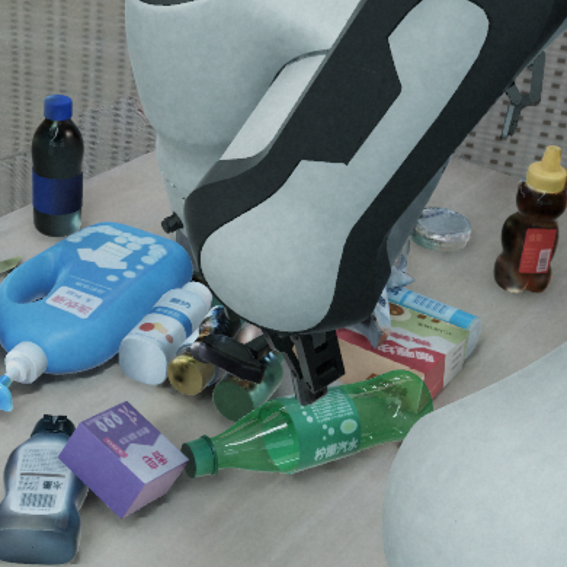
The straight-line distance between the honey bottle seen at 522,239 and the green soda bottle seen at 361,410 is 36 cm.
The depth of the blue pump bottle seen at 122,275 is 107 cm.
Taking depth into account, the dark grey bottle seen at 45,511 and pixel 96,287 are 28 cm apart.
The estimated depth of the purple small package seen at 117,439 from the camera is 86 cm.
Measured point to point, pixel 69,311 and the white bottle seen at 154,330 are 8 cm apart.
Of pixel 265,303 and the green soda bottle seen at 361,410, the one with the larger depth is the green soda bottle seen at 361,410.
